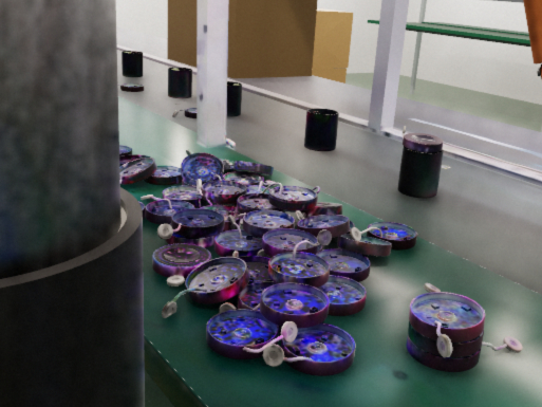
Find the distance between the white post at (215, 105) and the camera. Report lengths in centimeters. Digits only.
110
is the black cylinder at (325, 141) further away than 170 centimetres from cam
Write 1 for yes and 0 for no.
0
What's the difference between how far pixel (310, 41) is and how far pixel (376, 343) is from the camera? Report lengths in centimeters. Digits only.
152
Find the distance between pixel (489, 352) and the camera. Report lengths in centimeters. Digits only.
53
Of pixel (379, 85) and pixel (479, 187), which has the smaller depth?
pixel (479, 187)
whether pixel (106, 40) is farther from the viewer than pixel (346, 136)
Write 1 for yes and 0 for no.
0
